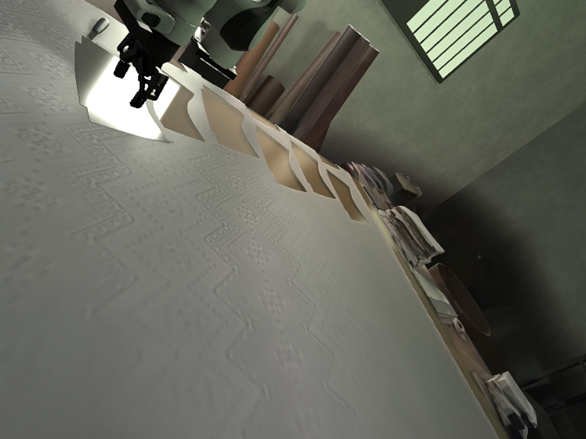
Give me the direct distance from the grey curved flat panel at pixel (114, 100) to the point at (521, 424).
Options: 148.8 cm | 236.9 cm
148.8 cm

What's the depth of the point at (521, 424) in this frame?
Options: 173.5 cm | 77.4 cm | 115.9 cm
115.9 cm

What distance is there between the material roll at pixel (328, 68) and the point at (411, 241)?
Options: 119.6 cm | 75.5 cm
119.6 cm

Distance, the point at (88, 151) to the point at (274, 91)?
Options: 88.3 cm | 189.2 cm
189.2 cm

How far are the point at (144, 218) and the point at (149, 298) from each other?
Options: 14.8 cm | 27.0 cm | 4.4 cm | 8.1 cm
14.8 cm

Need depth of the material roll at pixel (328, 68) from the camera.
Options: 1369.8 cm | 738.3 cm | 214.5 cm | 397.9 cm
214.5 cm

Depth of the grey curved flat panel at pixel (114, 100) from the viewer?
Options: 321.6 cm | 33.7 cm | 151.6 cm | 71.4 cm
71.4 cm

